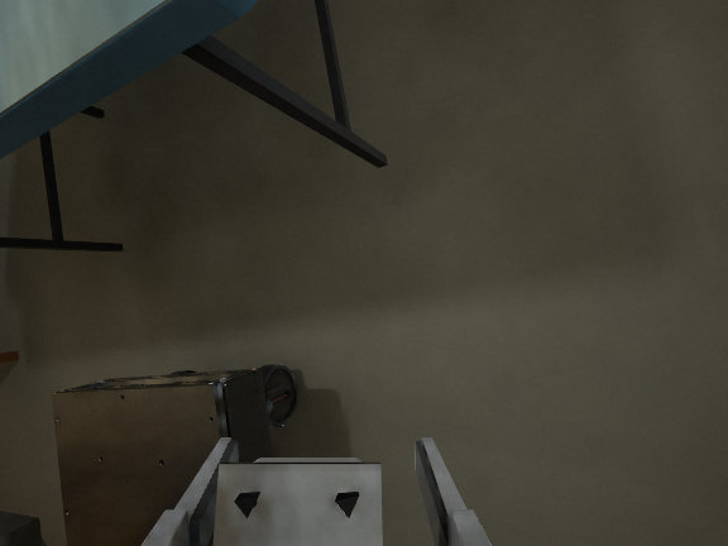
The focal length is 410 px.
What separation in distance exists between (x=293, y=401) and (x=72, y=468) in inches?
19.97

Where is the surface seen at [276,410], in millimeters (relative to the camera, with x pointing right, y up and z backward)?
(-216, -331, -989)

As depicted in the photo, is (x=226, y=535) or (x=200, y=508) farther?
(x=200, y=508)

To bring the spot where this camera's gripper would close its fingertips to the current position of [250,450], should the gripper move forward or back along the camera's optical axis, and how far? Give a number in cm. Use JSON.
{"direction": "forward", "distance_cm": 61.3}

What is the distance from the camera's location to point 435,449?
16.0cm

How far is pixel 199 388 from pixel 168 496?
9.07 inches

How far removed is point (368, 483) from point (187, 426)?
2.607ft

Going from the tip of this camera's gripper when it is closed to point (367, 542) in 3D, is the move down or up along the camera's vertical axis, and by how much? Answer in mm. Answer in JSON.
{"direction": "up", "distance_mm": 30}

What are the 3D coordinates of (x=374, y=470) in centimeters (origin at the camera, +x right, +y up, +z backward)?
(0.2, -3.3, -6.9)

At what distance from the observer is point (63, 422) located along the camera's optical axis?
0.901m

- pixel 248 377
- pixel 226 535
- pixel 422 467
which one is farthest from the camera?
pixel 248 377

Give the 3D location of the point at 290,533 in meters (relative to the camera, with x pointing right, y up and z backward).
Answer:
(-0.012, -0.042, -0.066)

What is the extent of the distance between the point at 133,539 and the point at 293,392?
441 millimetres

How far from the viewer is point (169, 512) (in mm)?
117

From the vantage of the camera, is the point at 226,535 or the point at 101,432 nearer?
the point at 226,535

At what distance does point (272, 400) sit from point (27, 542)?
0.488 meters

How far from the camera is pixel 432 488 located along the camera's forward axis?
0.454 feet

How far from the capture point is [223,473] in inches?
2.65

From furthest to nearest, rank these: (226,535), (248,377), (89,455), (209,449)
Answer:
1. (89,455)
2. (248,377)
3. (209,449)
4. (226,535)

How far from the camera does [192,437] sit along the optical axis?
0.743m

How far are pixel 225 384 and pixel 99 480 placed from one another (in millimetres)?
405

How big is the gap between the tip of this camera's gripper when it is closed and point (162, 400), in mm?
733

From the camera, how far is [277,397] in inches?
38.09

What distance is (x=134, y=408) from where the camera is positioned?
0.805 metres

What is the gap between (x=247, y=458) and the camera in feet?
2.515

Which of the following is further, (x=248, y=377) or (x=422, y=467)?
(x=248, y=377)

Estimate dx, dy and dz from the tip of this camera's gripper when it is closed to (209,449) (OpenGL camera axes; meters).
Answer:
(-0.264, -0.243, -0.561)
